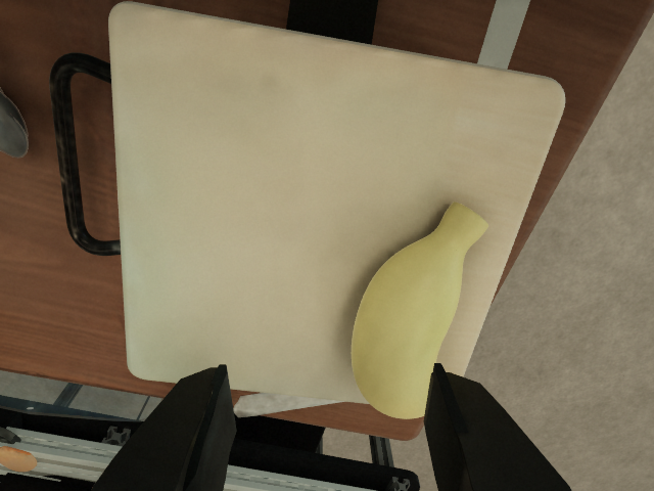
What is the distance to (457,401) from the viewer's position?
0.094 m

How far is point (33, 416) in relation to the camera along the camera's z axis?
1.253 ft

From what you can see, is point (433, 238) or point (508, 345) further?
point (508, 345)

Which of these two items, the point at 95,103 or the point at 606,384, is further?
the point at 606,384

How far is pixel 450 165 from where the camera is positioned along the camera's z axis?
142mm

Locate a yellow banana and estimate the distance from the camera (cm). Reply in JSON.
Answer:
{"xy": [396, 347], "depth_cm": 13.9}

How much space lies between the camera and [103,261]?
0.272 metres

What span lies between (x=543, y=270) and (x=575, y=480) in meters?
0.926

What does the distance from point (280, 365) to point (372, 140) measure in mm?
105

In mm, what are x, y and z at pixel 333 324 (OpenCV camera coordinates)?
(3, 33, 173)

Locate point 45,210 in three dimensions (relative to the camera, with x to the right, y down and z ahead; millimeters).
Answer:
(-175, -22, 255)

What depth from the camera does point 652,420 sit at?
1.327 metres

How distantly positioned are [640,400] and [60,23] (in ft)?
5.445

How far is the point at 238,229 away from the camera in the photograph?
15.2 cm

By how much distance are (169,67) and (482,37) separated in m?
0.168

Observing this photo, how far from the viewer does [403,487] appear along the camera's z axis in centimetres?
42.6

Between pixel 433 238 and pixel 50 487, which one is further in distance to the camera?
pixel 50 487

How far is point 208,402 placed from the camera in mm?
93
